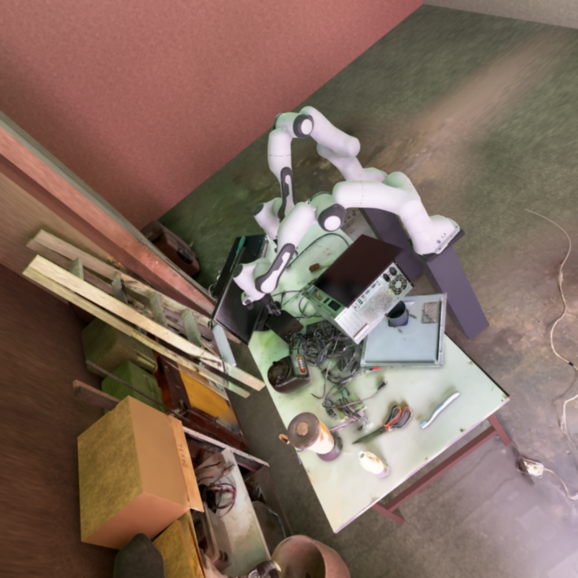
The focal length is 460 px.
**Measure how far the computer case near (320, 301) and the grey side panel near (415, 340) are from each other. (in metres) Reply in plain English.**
0.44 m

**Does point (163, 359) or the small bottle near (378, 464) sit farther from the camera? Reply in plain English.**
Point (163, 359), it's more distant.

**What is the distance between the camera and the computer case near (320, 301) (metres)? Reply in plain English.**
Roughly 2.06 m.

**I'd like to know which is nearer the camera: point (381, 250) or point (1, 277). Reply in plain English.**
It's point (381, 250).

